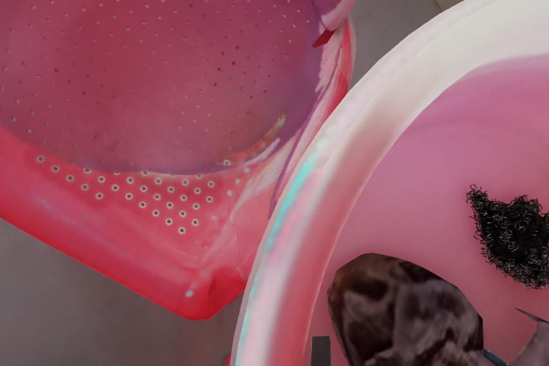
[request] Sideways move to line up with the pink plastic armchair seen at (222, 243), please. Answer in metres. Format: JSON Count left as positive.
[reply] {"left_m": 0.099}
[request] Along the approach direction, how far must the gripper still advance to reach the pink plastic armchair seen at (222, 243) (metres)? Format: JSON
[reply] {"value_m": 0.294}
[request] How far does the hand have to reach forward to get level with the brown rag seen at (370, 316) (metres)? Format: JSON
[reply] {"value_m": 0.073}
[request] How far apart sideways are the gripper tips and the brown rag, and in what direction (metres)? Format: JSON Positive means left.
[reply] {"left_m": -0.037}
